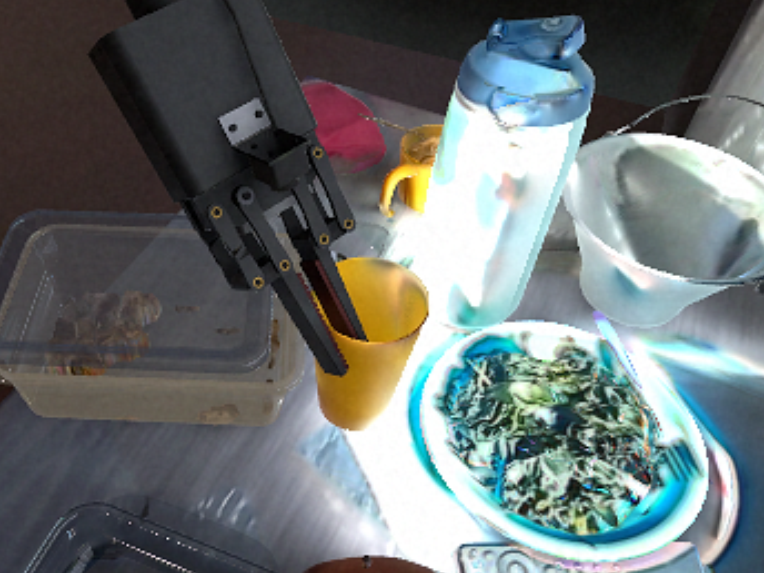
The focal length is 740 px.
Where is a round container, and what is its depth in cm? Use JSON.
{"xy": [676, 232], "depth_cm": 76.9}
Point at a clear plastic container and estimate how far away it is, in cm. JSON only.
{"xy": [89, 258], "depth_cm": 67.3}
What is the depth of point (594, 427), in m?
0.635
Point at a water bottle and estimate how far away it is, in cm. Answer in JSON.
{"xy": [469, 245], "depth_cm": 65.6}
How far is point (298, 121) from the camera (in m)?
0.427
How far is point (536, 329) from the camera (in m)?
0.716
